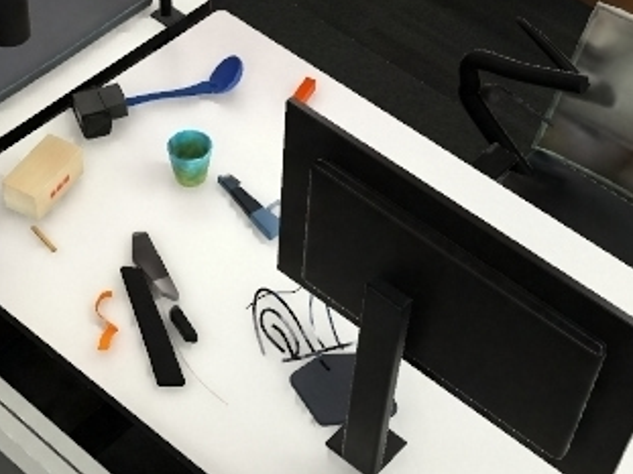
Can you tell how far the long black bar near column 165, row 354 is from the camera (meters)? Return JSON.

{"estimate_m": 1.99}

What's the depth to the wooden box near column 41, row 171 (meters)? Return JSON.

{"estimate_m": 2.15}

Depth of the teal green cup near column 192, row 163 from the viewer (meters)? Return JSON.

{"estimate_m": 2.17}

